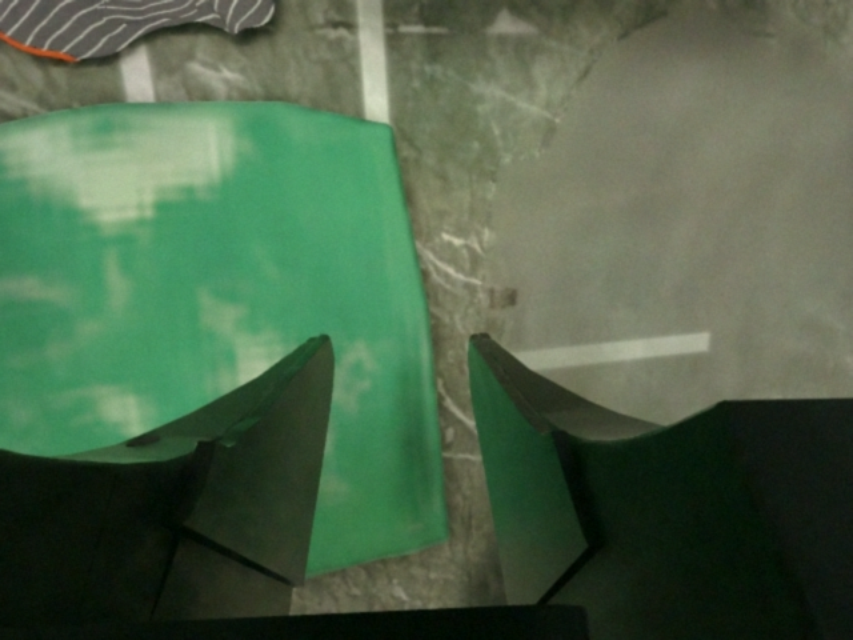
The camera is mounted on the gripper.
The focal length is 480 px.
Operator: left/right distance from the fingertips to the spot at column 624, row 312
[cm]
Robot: That's 12.1 cm right.
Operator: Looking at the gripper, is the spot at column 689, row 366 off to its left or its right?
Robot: Should be right.
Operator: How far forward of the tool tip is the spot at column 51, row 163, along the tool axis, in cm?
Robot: Around 9.0 cm to go.
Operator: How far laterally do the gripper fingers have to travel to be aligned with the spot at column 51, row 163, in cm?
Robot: 14.0 cm left or so.
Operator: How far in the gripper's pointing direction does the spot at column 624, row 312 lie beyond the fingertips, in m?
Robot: Roughly 0.074 m ahead of the tips.
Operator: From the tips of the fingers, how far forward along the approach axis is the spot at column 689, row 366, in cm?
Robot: 5.7 cm more.
